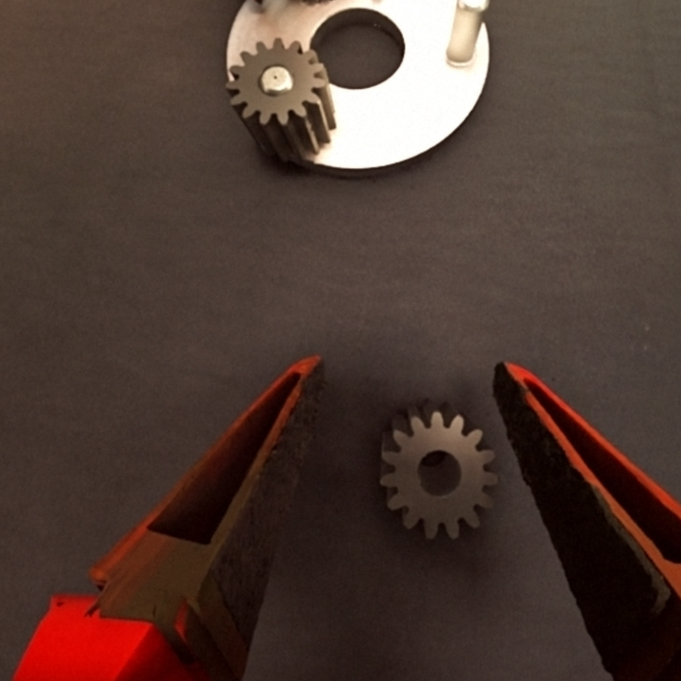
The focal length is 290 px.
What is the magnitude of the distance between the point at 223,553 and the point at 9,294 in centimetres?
19.4

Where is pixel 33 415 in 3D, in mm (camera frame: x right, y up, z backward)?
(-133, -27, -168)

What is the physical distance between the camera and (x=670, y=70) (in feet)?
0.337

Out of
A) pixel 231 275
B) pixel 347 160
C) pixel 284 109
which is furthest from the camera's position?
pixel 231 275

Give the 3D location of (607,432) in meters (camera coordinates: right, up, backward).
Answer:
(0.121, -0.038, -0.119)

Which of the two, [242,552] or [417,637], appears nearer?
[242,552]

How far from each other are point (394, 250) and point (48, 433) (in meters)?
0.178

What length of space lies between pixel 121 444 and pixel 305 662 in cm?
11.8

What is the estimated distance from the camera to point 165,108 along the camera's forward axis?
155 millimetres

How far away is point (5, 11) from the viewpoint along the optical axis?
0.564 ft

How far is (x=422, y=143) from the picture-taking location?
122 millimetres

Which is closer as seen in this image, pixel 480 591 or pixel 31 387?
pixel 480 591

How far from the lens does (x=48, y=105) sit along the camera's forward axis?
167mm

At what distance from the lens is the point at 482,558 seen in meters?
0.132

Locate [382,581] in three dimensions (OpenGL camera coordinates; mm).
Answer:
(22, -94, -140)

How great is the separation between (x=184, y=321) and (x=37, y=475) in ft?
0.292

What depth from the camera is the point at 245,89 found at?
111mm

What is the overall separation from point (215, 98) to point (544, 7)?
19.2cm

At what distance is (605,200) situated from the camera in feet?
0.372

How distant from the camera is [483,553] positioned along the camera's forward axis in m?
0.131

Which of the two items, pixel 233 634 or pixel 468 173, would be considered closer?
pixel 233 634

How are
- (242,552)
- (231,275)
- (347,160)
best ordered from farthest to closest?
(231,275), (347,160), (242,552)

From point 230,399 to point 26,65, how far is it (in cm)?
22.0
